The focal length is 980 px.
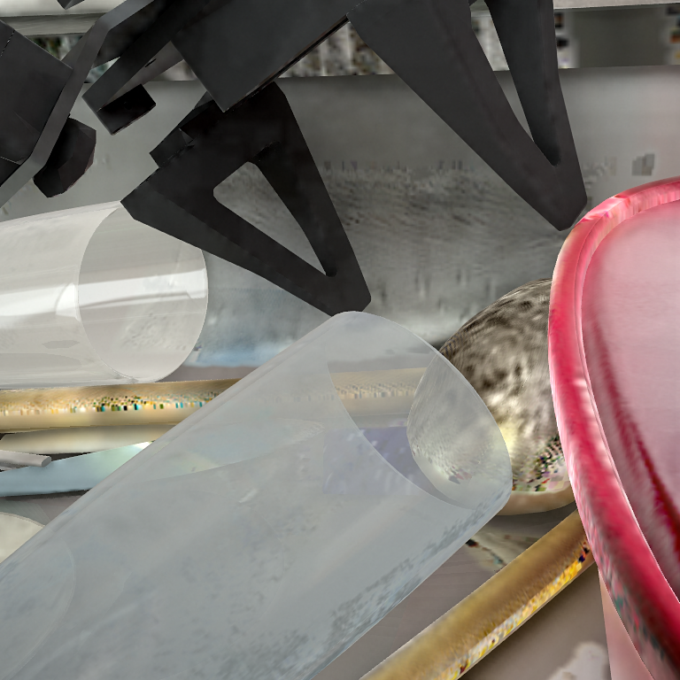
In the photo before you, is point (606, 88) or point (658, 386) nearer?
point (658, 386)

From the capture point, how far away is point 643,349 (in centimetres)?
17.4

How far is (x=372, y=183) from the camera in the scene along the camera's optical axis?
0.367m

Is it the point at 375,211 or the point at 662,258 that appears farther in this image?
the point at 375,211

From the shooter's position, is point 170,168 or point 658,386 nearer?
point 658,386

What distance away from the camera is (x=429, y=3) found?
202 mm

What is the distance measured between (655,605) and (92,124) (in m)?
0.335

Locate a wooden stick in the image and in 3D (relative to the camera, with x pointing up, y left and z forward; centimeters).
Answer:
(508,613), at (-6.4, -3.9, 22.9)

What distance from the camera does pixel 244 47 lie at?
23.4cm

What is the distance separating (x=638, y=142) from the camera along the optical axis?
1.092 ft

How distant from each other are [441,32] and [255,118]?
0.377 feet

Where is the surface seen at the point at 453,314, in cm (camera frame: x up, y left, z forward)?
(0.9, -4.2, 36.6)

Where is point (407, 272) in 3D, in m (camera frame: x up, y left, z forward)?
(0.026, -0.026, 0.372)

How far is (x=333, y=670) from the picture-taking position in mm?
234

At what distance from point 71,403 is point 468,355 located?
14.3 cm

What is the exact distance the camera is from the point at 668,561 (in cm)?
12.3

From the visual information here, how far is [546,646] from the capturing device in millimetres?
234

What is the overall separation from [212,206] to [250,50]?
65 millimetres
